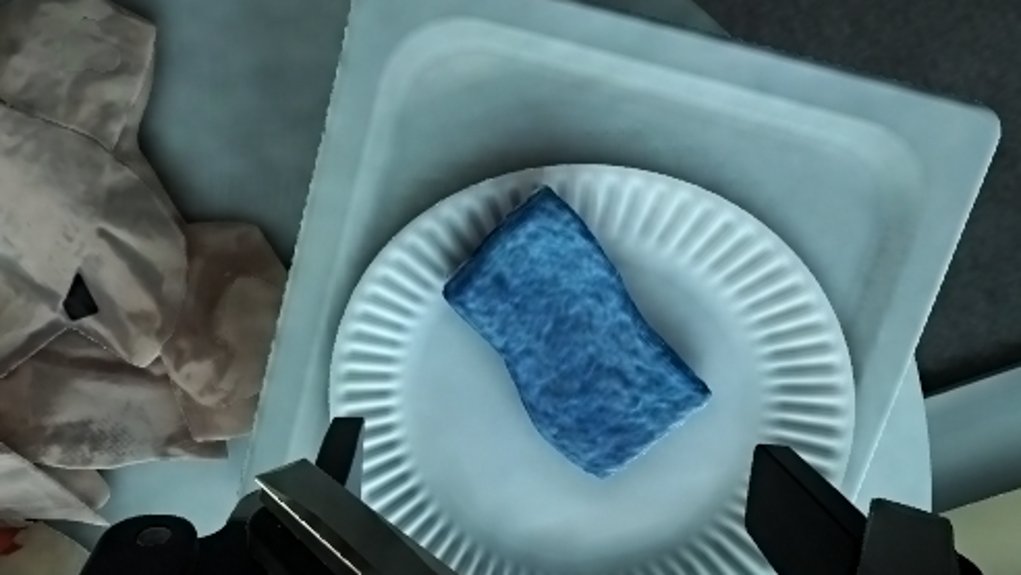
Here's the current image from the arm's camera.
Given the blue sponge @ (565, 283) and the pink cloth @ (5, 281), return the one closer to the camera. The blue sponge
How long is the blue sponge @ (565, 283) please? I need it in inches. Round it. 4 inches
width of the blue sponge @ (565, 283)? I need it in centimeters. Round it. 6 centimeters
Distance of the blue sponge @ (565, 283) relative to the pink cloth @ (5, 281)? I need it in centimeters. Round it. 38 centimeters
